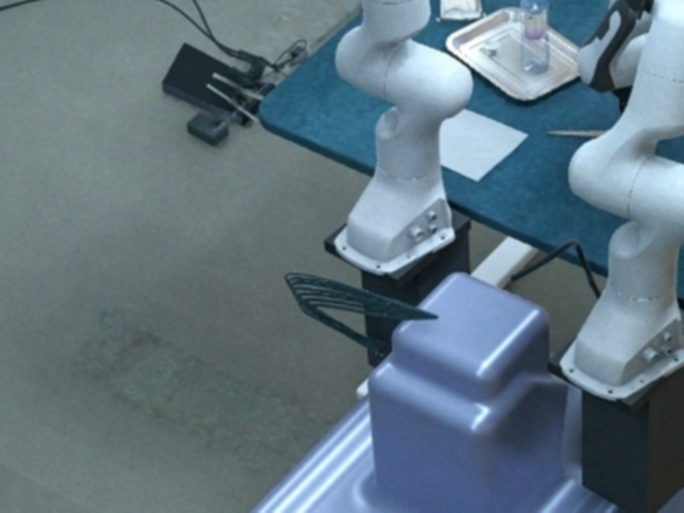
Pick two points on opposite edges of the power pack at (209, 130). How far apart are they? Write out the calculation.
True size ≈ 9.2 cm
Endpoints: (189, 120), (224, 137)
Size in the image = √((224 − 189)² + (137 − 120)²) = 39 px
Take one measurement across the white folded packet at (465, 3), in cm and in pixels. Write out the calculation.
True size ≈ 7.8 cm
Endpoints: (440, 5), (480, 2)
Size in the image = √((480 − 440)² + (5 − 2)²) = 40 px
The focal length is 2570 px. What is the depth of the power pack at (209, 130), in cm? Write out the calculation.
Distance = focal length × true size / size in the image = 2570 × 9.2 / 39 = 606.3 cm
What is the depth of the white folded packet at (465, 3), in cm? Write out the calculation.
Distance = focal length × true size / size in the image = 2570 × 7.8 / 40 = 501.1 cm
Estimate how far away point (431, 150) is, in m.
4.430
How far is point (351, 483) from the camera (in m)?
4.627
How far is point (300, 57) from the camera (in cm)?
616.5
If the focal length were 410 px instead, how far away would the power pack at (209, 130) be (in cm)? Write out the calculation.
Distance = focal length × true size / size in the image = 410 × 9.2 / 39 = 96.7 cm
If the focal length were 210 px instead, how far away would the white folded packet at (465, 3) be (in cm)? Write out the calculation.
Distance = focal length × true size / size in the image = 210 × 7.8 / 40 = 41.0 cm
